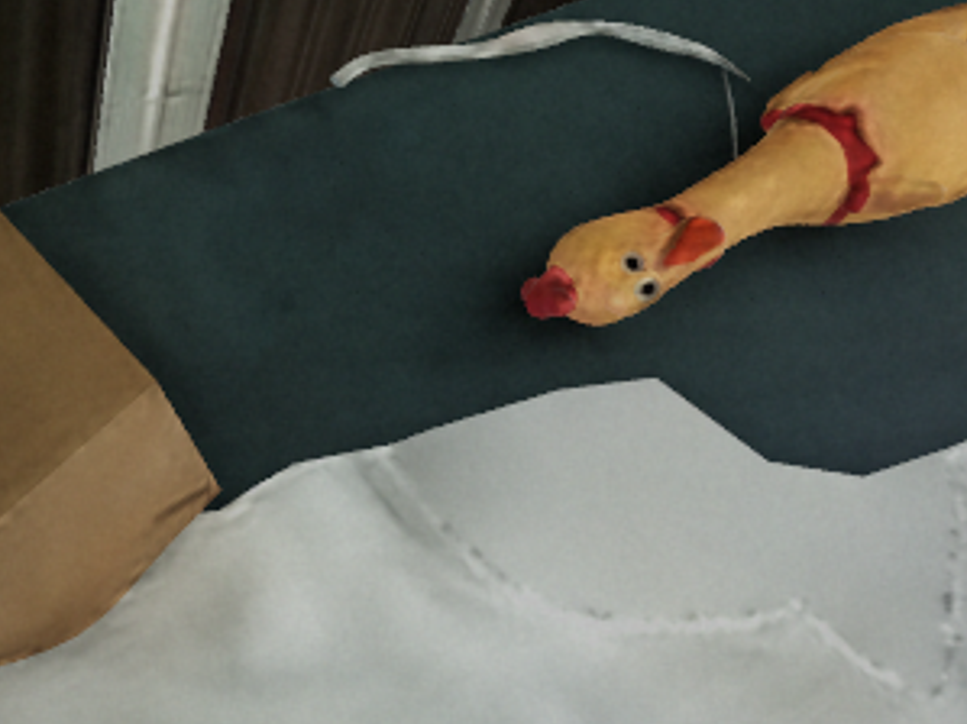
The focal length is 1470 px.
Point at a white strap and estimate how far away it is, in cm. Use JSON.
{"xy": [557, 30], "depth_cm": 62.0}
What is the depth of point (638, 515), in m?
0.50
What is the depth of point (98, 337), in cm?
41.9
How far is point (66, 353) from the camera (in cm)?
41.8
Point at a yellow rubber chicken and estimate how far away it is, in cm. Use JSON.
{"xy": [852, 163], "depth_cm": 55.7}
